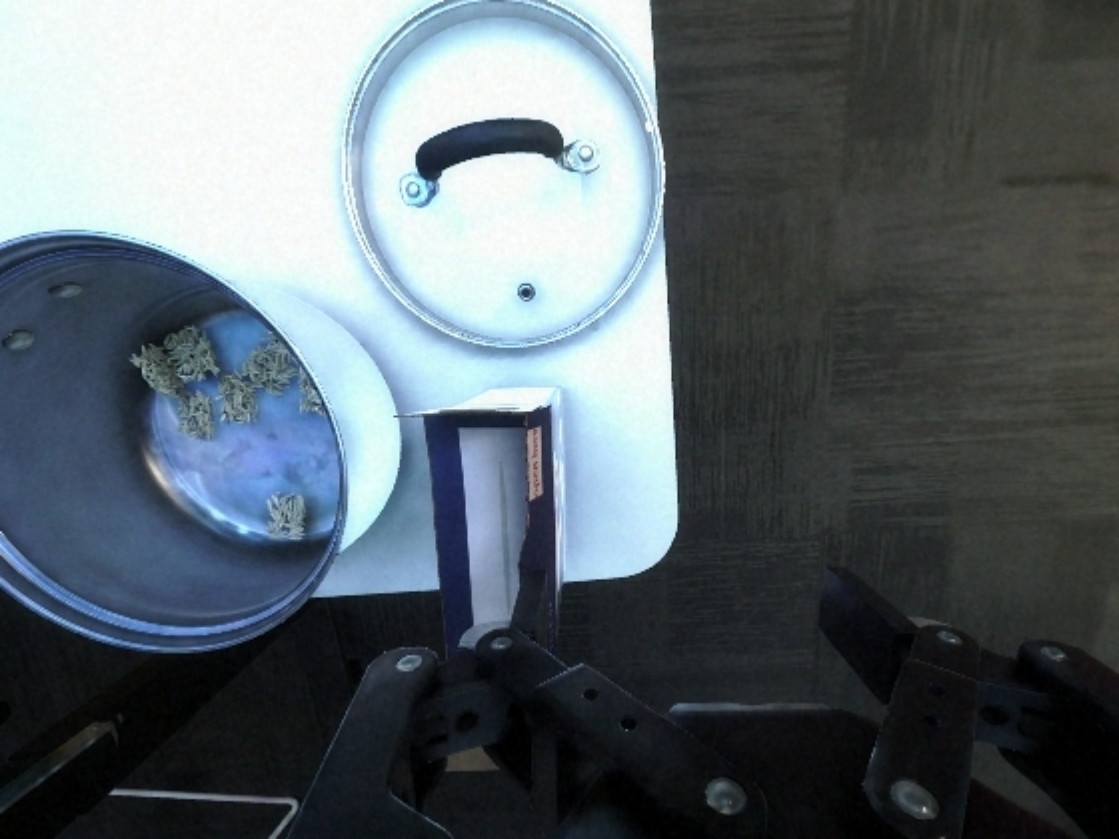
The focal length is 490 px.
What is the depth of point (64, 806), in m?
0.48
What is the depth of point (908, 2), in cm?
76.9
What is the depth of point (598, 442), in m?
0.30
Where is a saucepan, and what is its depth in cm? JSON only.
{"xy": [10, 454], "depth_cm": 22.9}
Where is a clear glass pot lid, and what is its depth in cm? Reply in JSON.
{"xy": [498, 106], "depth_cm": 23.6}
